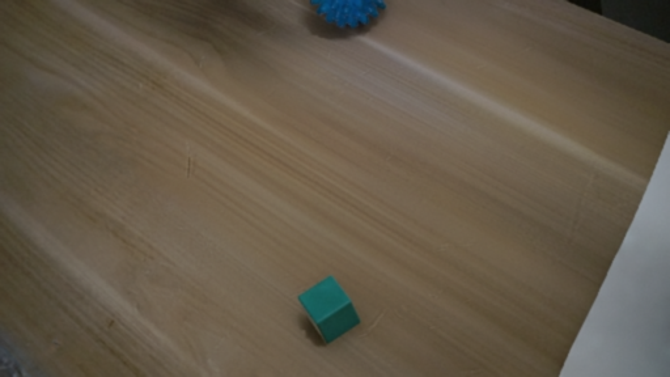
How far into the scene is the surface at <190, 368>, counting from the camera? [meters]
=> 0.714 m
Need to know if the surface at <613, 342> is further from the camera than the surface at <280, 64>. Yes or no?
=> no
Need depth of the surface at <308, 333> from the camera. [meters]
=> 0.706 m
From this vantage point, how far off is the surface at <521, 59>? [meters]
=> 0.809 m
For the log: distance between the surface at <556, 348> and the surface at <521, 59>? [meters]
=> 0.248 m
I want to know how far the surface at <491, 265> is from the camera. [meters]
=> 0.701 m
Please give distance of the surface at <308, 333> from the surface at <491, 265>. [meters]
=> 0.125 m
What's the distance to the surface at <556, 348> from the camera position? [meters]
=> 0.650 m
